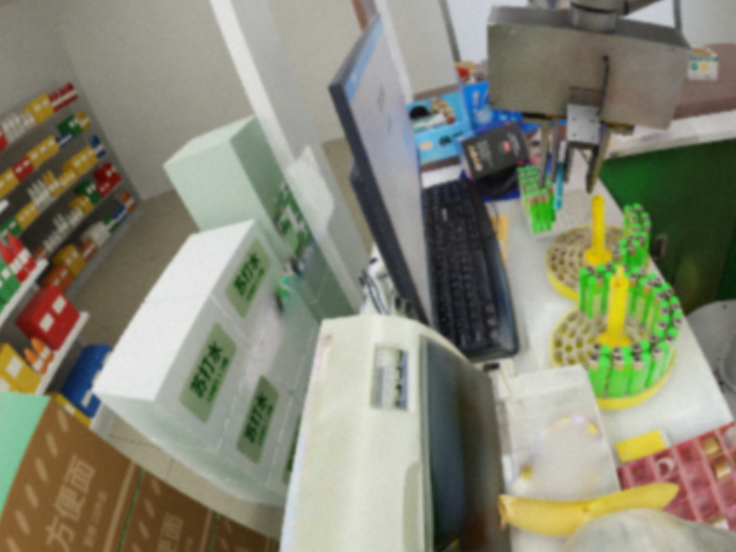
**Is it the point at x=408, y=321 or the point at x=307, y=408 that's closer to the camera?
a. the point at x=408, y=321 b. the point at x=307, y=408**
b

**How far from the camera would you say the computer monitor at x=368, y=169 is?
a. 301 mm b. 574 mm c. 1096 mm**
a

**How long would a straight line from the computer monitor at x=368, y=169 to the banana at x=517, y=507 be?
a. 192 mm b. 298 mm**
b

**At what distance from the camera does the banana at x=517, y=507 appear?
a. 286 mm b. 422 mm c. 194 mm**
a

